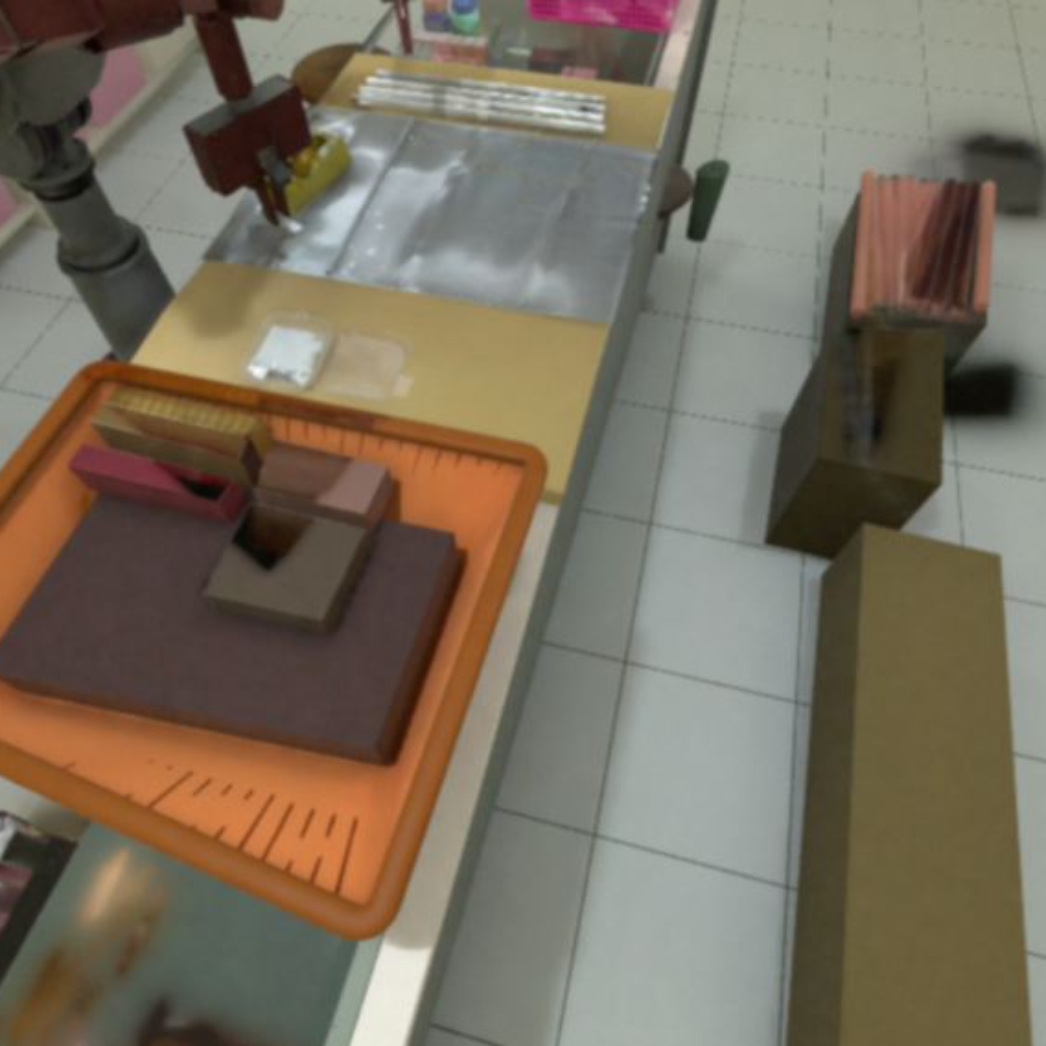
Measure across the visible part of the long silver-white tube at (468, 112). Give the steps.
Physical size ≈ 47.0 cm
Endpoints: (352, 99), (605, 129)
Size in the image = √((605 - 352)² + (129 - 99)²) = 255 px
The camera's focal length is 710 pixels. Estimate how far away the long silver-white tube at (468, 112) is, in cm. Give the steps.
Depth = focal length · physical size / size in the image = 710 · 47.0 / 255 = 130.9 cm
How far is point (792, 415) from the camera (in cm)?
187.8
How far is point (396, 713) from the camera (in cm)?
70.1
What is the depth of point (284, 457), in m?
0.764
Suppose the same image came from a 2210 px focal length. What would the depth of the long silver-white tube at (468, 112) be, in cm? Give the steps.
Depth = focal length · physical size / size in the image = 2210 · 47.0 / 255 = 407.3 cm
